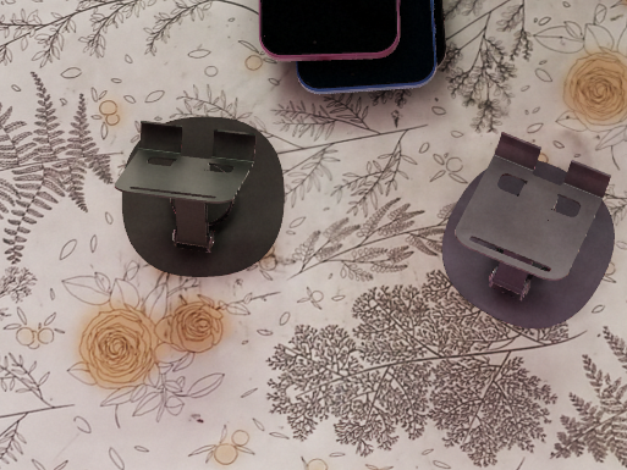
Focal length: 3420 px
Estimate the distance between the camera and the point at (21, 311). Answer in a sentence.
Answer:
Relative to the camera, the point at (21, 311) sits at a depth of 1.75 metres.
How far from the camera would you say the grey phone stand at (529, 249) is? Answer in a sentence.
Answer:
The image puts the grey phone stand at (529, 249) at a depth of 1.64 metres.
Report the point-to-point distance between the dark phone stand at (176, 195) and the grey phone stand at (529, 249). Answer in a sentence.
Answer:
The real-world distance between the dark phone stand at (176, 195) and the grey phone stand at (529, 249) is approximately 0.17 metres.
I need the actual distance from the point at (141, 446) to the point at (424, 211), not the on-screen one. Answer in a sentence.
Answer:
The point at (141, 446) and the point at (424, 211) sit about 0.19 metres from each other.
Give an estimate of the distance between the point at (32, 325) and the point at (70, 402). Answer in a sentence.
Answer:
Measured point to point, the point at (32, 325) and the point at (70, 402) are 0.04 metres apart.
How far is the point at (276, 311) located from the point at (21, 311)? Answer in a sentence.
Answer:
Going straight from the point at (276, 311) to the point at (21, 311) covers 0.13 metres.
